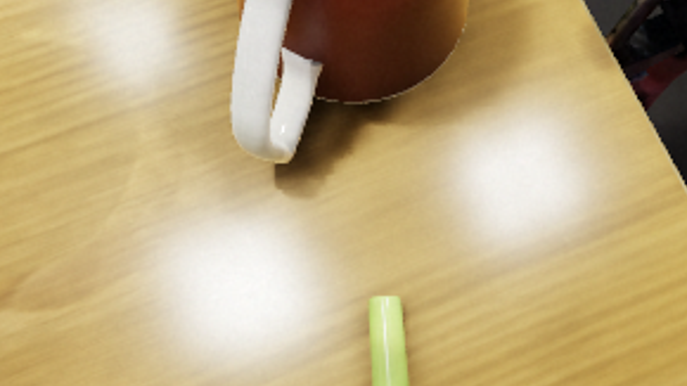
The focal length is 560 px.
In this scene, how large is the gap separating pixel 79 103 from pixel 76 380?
10.2 centimetres

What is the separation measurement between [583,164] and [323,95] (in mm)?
102

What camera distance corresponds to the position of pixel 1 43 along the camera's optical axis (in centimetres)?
23.7

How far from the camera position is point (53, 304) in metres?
0.203

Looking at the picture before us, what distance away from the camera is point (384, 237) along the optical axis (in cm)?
20.4

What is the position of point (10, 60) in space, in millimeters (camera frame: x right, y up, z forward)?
(-126, 49, 235)

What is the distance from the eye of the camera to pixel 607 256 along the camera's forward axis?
19.6 cm

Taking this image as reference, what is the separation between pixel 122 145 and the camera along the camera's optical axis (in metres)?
0.221

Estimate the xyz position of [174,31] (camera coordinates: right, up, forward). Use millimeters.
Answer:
(-65, 62, 235)

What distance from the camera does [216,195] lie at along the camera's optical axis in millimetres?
212

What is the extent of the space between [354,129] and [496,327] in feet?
0.297

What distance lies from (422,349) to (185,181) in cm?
10.6

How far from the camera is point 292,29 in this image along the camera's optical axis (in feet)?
0.622

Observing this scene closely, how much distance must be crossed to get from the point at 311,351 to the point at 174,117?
4.04 inches

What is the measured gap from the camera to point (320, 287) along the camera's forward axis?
0.654 ft

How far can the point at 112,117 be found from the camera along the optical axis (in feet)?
0.737

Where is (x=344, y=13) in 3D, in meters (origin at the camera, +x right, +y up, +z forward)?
(0.001, 0.053, 0.174)
